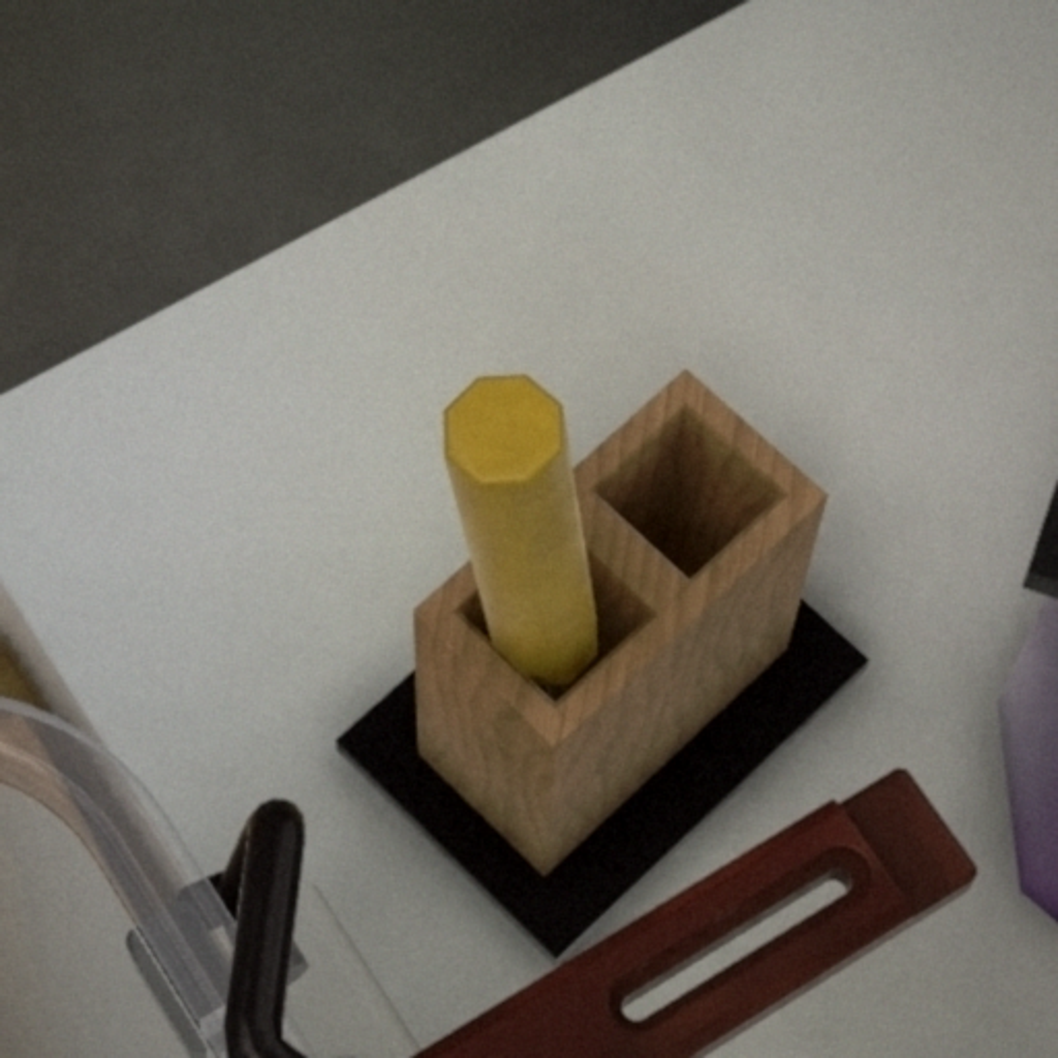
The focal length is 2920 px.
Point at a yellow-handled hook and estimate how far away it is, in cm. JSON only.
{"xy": [523, 577], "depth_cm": 41.8}
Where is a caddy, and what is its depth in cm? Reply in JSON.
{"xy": [709, 604], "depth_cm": 46.0}
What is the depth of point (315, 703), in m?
0.527
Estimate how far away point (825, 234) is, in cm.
57.0
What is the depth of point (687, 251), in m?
0.568
